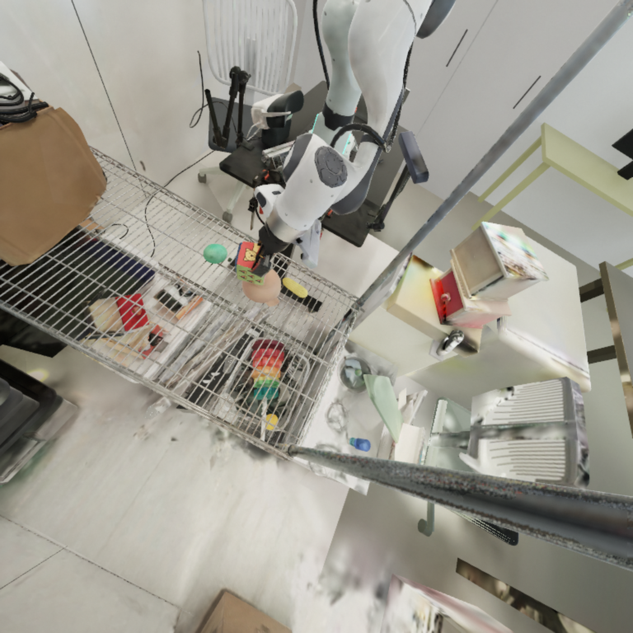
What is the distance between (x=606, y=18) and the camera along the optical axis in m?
0.280

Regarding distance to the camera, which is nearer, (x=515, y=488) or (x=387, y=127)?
(x=515, y=488)

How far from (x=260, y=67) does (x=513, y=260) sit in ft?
5.823

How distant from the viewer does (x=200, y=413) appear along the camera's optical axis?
627 millimetres

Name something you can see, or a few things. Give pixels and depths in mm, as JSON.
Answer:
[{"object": "small red box", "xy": [461, 308], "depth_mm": 758}, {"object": "office chair", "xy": [248, 60], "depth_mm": 1464}]

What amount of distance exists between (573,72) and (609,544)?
0.494 m

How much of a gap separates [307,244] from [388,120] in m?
0.283

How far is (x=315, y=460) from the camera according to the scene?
1.345 feet

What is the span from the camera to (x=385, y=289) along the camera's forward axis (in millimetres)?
830

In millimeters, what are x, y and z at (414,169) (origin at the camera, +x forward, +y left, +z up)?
(641, -248, 373)

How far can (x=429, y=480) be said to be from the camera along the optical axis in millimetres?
167

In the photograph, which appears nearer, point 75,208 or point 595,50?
point 595,50

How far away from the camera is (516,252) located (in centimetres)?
68.2

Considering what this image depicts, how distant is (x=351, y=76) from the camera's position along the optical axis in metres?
0.802

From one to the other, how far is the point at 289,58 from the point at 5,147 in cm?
155.2

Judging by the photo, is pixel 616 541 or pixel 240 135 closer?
pixel 616 541

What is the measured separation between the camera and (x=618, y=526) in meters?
0.084

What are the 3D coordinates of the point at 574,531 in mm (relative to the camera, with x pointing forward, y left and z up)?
(94, -96, -80)
